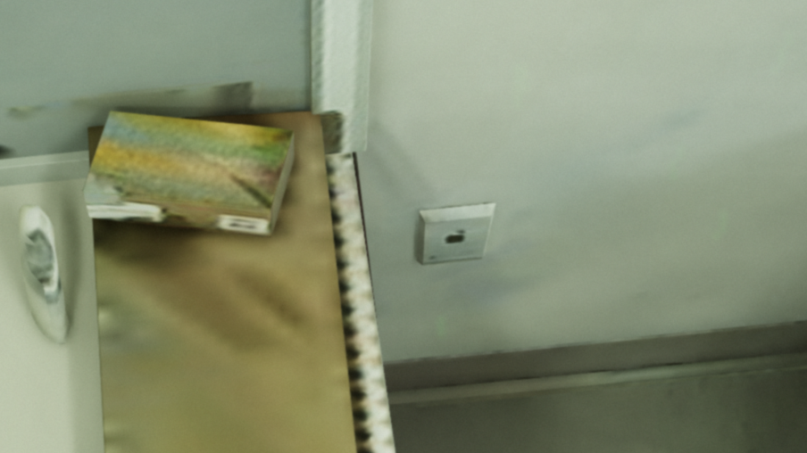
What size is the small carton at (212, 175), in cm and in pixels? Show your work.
Actual span ~ 15.6 cm
Edge pixels: (92, 163), (287, 184)
Span in the image = sqrt((287 - 92)**2 + (184 - 163)**2) = 196 px
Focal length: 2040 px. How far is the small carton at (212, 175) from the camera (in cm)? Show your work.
Depth = focal length * actual span / span in the image = 2040 * 15.6 / 196 = 162.4 cm
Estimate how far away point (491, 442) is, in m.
2.428
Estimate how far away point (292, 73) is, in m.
1.641
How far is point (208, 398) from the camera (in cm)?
158.0
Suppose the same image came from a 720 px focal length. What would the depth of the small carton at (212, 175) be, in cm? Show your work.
Depth = focal length * actual span / span in the image = 720 * 15.6 / 196 = 57.3 cm
